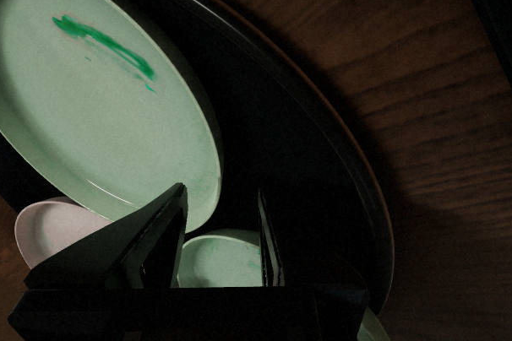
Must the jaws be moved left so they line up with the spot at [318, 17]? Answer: No.
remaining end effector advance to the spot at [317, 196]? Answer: Estimated 2 centimetres.
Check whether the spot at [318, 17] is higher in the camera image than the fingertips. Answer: Yes.
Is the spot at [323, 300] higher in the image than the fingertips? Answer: No.
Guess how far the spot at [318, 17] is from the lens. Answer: 13 centimetres, roughly.
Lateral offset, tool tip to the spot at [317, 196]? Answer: Approximately 5 centimetres to the right.
